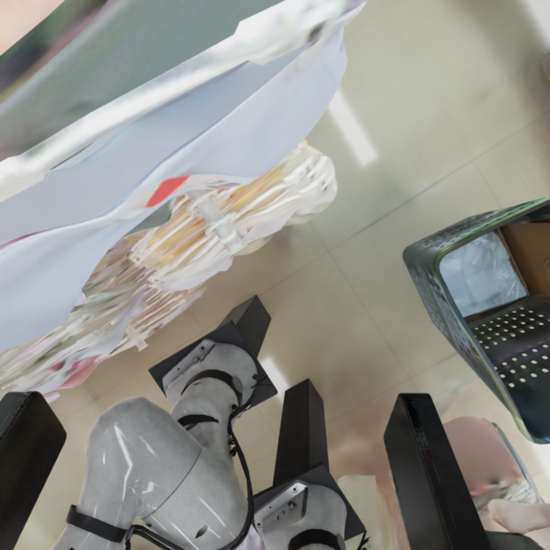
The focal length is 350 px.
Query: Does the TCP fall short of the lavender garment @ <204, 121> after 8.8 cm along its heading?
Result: Yes
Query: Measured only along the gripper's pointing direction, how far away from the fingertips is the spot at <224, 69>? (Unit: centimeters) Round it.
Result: Approximately 7 cm
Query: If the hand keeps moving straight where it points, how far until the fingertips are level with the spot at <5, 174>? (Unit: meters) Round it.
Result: Approximately 0.05 m
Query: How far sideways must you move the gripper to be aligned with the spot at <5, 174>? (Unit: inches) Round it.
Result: 3 in to the left
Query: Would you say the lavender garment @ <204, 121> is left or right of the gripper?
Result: Left
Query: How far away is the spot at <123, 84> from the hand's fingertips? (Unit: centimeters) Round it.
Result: Approximately 15 cm
